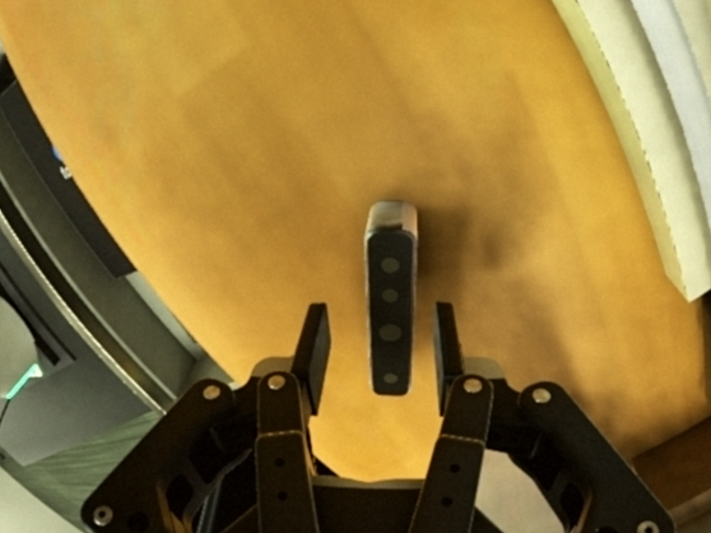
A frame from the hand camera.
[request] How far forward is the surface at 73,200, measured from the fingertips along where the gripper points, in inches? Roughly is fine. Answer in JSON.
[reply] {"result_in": 6}
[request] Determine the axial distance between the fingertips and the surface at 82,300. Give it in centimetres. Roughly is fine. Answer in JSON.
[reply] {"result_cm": 13}
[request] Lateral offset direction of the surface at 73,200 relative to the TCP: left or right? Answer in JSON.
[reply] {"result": "left"}
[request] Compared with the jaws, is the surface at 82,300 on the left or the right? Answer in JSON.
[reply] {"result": "left"}
